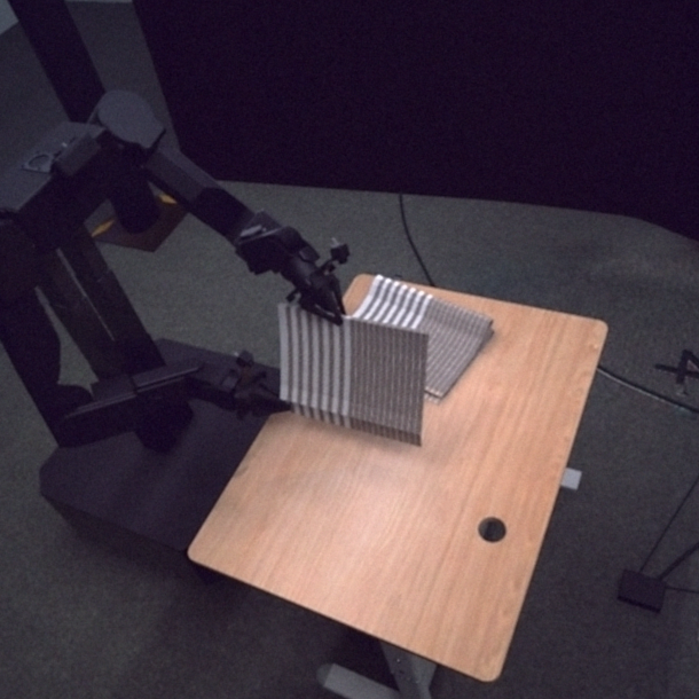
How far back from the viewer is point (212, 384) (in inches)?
58.12

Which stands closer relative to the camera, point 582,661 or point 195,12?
point 582,661

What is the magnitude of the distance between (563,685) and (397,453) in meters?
0.747

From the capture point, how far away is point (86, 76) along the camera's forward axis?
2.622 metres

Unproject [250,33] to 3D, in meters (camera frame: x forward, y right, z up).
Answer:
(2.725, -0.378, 1.203)

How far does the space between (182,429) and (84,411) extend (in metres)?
0.652

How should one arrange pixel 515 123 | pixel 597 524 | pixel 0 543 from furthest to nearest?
pixel 515 123
pixel 0 543
pixel 597 524

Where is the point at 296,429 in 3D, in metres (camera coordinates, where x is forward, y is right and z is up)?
(1.481, -0.111, -0.166)

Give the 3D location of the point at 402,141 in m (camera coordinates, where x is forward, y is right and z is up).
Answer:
(2.812, 0.209, 0.817)

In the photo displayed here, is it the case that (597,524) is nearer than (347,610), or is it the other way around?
(347,610)

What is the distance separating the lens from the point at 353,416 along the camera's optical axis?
1372 millimetres

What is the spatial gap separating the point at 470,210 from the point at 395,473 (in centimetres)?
171.6

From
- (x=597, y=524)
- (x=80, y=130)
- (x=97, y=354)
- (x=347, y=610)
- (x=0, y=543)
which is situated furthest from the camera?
(x=0, y=543)

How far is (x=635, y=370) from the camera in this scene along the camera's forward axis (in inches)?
86.79

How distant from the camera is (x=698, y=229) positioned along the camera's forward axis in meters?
2.496

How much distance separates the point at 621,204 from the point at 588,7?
72.5 centimetres

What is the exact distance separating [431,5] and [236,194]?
1.204m

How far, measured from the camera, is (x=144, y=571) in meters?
2.023

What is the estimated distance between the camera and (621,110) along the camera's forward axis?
7.885 ft

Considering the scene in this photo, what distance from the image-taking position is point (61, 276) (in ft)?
4.937

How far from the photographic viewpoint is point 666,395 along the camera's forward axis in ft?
6.977

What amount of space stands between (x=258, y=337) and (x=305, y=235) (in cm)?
56.3
